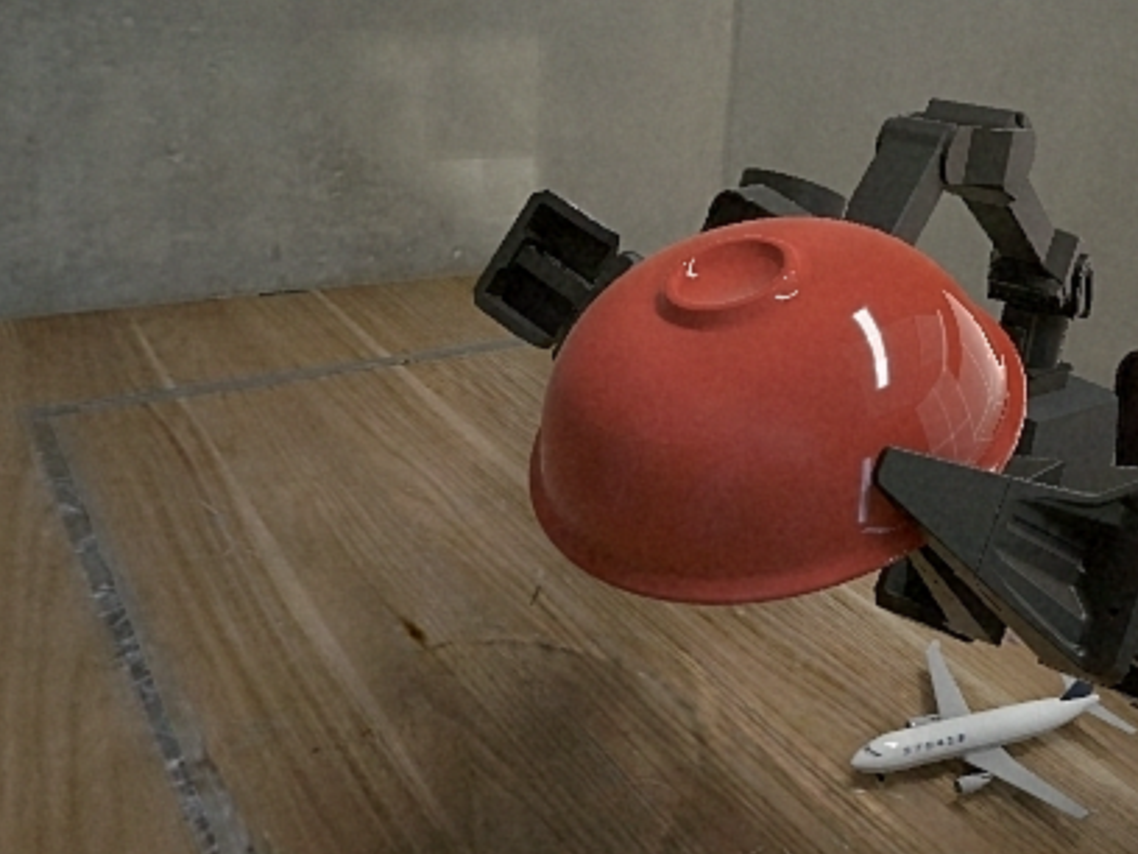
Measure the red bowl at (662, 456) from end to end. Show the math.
True size ≈ 13.8 cm
Endpoints: (597, 578), (928, 258)
Size in pixels = sqrt((928 - 597)^2 + (578 - 258)^2) = 460 px
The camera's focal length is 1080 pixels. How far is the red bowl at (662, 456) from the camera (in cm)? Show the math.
Distance from the camera = focal length * true size / size in pixels = 1080 * 13.8 / 460 = 32.4 cm
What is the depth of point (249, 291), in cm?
106.9
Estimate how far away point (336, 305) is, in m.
1.063
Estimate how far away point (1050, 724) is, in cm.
52.9
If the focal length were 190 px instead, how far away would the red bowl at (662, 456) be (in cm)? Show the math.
Distance from the camera = focal length * true size / size in pixels = 190 * 13.8 / 460 = 5.7 cm
